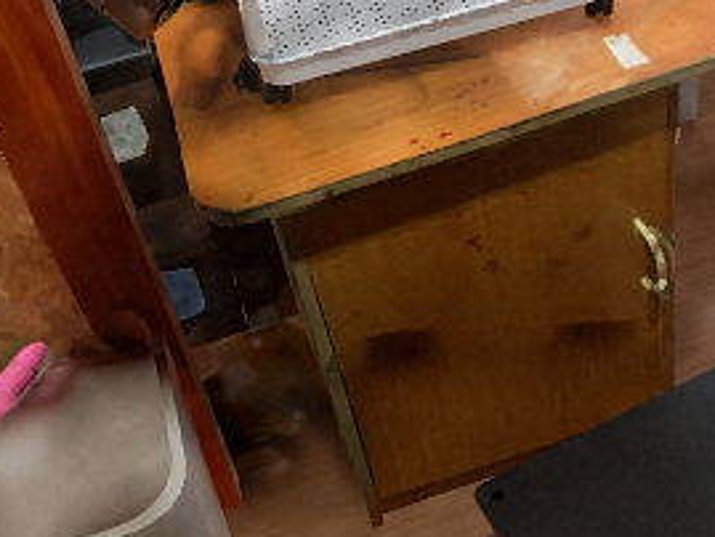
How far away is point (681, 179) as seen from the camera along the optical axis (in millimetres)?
1805

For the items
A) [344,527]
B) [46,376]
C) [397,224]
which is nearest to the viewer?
[397,224]

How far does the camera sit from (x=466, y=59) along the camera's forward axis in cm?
108.3

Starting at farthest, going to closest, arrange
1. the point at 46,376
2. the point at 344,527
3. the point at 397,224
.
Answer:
the point at 344,527, the point at 46,376, the point at 397,224

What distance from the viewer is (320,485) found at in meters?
1.50

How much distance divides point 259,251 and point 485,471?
1.571 feet

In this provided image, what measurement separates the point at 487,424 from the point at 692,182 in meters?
0.67

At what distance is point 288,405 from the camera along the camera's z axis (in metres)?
1.61

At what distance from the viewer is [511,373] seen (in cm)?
131.2

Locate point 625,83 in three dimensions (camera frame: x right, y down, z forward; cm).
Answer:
(25.2, -17.4, 100.6)

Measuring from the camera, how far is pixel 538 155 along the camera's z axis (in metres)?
1.08

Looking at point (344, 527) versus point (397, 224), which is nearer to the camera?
point (397, 224)

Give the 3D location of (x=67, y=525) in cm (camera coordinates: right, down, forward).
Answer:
(-28.5, 25.2, 103.8)

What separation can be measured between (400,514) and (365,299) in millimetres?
419

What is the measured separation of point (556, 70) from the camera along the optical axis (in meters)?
1.04

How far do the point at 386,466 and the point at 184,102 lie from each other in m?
0.55

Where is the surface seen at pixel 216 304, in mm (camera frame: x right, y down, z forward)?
(-209, 53, 1564)

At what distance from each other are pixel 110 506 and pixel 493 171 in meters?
0.51

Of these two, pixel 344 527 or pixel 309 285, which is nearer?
pixel 309 285

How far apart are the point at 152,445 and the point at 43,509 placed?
4.86 inches

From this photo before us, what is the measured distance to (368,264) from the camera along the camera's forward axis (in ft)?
3.67

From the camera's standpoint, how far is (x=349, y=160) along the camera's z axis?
1001mm
